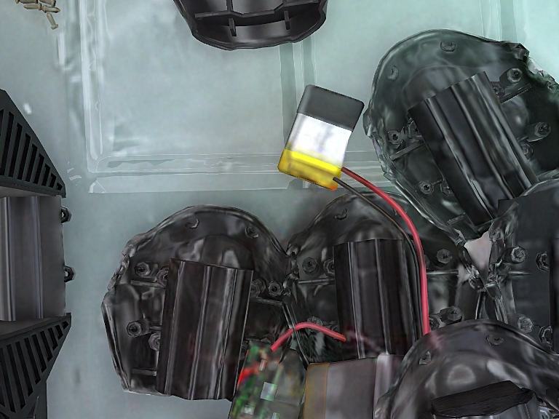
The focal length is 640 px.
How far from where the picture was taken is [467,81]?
7.07 inches

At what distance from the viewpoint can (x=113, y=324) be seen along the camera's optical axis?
0.620 ft

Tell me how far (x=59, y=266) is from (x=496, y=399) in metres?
0.128

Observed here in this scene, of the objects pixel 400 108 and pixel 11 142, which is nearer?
pixel 11 142

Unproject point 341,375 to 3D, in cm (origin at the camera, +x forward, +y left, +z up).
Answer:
(17.2, -1.7, -4.5)

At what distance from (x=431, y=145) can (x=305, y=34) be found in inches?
2.08

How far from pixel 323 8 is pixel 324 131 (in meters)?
0.037

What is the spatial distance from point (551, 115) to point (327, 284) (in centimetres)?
8.3

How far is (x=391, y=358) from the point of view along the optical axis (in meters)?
0.168

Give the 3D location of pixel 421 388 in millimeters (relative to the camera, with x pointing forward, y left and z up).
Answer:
(154, -34, -43)

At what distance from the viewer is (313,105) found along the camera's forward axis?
0.200 meters

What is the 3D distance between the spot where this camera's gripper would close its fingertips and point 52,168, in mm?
31

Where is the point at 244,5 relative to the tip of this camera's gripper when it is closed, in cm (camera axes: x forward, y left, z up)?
(0.3, -6.9, 8.1)

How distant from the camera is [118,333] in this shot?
191 millimetres

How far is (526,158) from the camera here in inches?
7.22

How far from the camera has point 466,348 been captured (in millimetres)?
153

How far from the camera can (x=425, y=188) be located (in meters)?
0.187

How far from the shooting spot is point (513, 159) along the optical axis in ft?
0.588

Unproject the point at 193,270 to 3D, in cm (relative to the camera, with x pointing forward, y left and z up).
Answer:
(18.3, 2.5, -1.8)

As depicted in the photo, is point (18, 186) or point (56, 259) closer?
point (18, 186)

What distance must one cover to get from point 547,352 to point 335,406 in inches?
2.20

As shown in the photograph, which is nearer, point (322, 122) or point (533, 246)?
point (533, 246)

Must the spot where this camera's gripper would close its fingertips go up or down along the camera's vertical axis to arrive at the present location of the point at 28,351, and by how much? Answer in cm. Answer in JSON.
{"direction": "down", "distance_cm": 2.3}

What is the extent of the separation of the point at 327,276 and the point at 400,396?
5.8 cm
